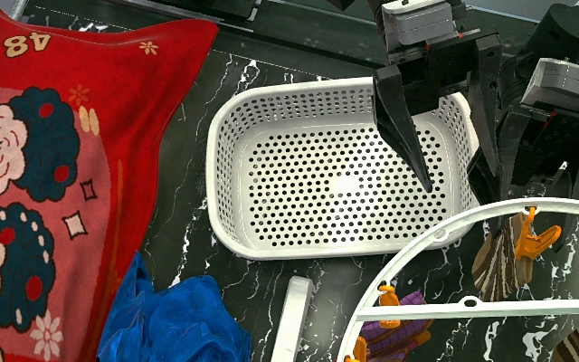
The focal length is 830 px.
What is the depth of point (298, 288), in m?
1.101
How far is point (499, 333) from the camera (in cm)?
107.8
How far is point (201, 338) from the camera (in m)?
1.066
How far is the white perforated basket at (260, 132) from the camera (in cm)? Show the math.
Physical size: about 24.6 cm
Edge pixels: (337, 79), (348, 256)
Size in the image = sqrt((348 - 337)^2 + (256 - 79)^2) = 177 px
Depth = focal length * physical size / size in the image = 830 * 24.6 / 177 = 115.4 cm
